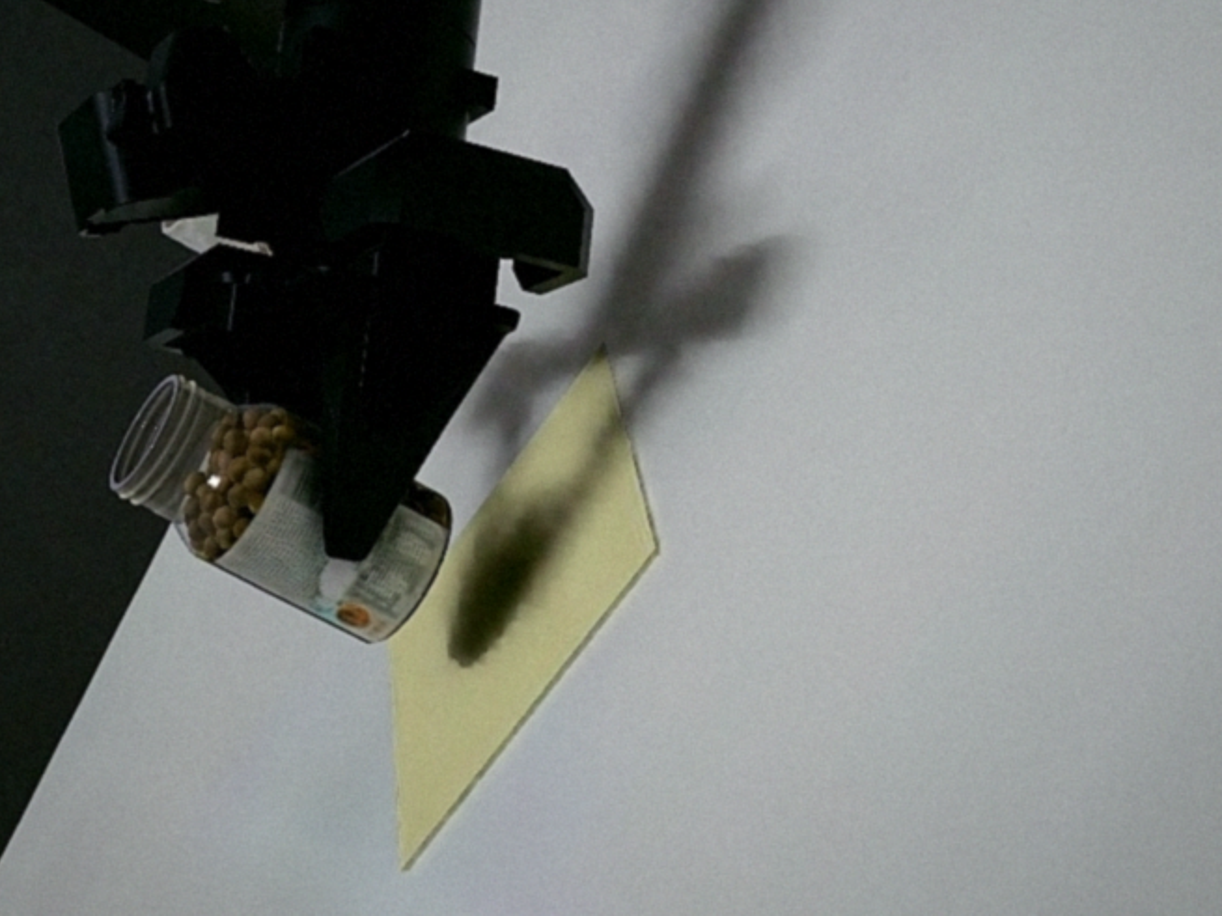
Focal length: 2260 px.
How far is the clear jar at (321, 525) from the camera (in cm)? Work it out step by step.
Actual span ≈ 9.5 cm
Edge pixels: (130, 425), (432, 583)
Span in the image = √((432 - 130)² + (583 - 425)²) = 341 px
Distance from the camera = focal length · actual span / span in the image = 2260 · 9.5 / 341 = 63.0 cm
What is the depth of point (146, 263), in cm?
239.6
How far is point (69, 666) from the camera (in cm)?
234.4
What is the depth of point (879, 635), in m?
0.464
